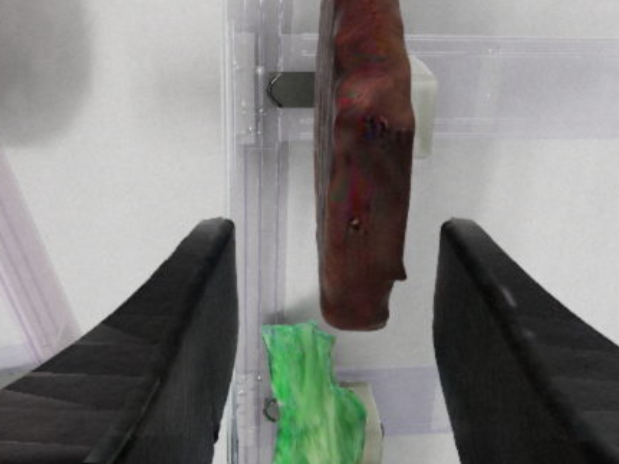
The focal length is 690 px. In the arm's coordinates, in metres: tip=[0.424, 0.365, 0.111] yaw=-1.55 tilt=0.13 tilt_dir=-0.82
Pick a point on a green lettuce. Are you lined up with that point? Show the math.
Green lettuce: at (302, 364)
Spot straight below the gripper: (293, 101)
Offset right in the picture ≈ 0.000 m
Offset up in the picture ≈ -0.089 m
Picture right, in the arm's axes = (cos(yaw), sin(yaw)) = (cos(-1.55), sin(-1.55)) = (0.021, -1.000)
Picture up, in the arm's axes = (-sin(yaw), cos(yaw)) = (1.000, 0.021)
Move = offset right × picture right + offset up × picture up = 0.000 × (0.021, -1.000) + (-0.089) × (1.000, 0.021) = (-0.089, -0.002) m
New position = tip + move = (0.424, 0.365) + (-0.089, -0.002) = (0.335, 0.363) m
Distance to move = √((-0.089)² + (-0.002)²) = 0.089 m
Lined up (within 0.02 m)? 0.089 ≥ 0.02, so no
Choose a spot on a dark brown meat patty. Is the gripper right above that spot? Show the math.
Dark brown meat patty: at (361, 2)
Spot straight below the gripper: (293, 101)
Offset right in the picture ≈ 0.010 m
Offset up in the picture ≈ 0.040 m
Picture right, in the arm's axes = (cos(yaw), sin(yaw)) = (cos(-1.55), sin(-1.55)) = (0.021, -1.000)
Picture up, in the arm's axes = (-sin(yaw), cos(yaw)) = (1.000, 0.021)
Move = offset right × picture right + offset up × picture up = 0.010 × (0.021, -1.000) + 0.040 × (1.000, 0.021) = (0.040, -0.009) m
New position = tip + move = (0.424, 0.365) + (0.040, -0.009) = (0.464, 0.356) m
Distance to move = √(0.040² + (-0.009)²) = 0.041 m
Lined up (within 0.02 m)? 0.041 ≥ 0.02, so no
